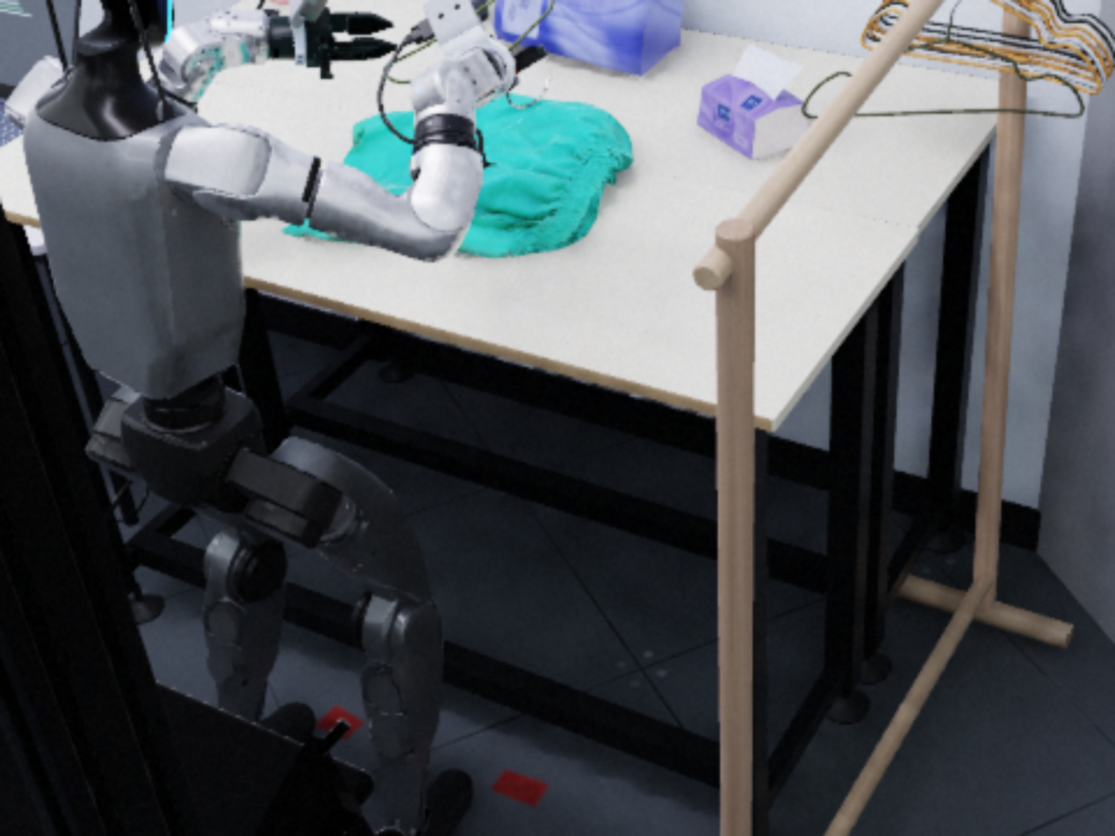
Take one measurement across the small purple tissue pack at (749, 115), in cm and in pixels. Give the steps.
Real span: about 12.5 cm
Endpoints: (729, 146), (786, 60)
Apparent span = sqrt((786 - 729)^2 + (146 - 60)^2) = 103 px
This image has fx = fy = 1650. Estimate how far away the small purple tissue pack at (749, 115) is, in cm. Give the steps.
Distance from the camera = focal length * real span / apparent span = 1650 * 12.5 / 103 = 200.2 cm
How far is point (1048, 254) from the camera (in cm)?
227.5
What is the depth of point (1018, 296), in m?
2.337
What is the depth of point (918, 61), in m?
2.212
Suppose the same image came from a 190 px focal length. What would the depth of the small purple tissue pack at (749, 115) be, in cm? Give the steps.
Distance from the camera = focal length * real span / apparent span = 190 * 12.5 / 103 = 23.1 cm
